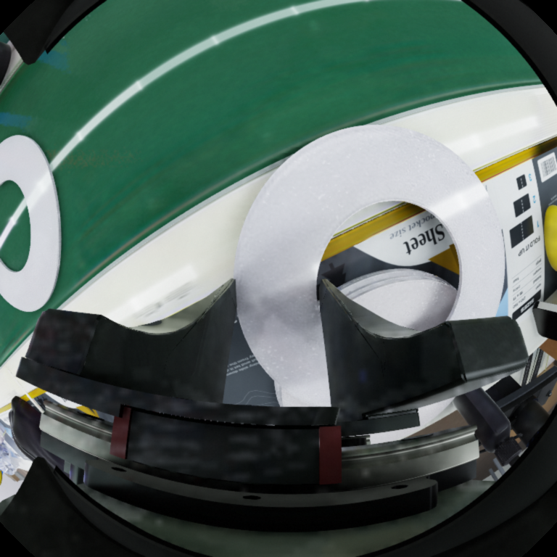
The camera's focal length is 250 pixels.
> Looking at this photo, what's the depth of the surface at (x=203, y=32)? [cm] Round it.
12
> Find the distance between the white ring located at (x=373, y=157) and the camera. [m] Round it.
0.13
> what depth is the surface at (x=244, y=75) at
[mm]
139
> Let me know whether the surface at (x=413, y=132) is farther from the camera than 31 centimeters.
no
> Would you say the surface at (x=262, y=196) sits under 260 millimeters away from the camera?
yes
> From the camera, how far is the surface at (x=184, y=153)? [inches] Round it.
6
